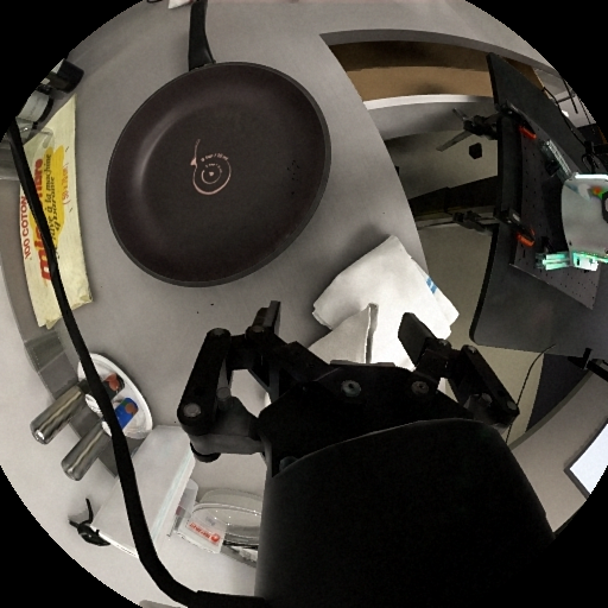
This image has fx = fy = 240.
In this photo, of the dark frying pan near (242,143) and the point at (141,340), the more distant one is the point at (141,340).
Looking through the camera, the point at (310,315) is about 34 centimetres away.
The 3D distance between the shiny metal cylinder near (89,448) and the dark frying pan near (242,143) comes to 58 centimetres.
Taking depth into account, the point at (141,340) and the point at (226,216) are 26 centimetres apart.
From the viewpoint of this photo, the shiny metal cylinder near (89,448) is 25 centimetres away.
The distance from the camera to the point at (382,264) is 29 centimetres.
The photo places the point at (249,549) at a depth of 47 centimetres.
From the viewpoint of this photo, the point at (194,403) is 7 centimetres away.
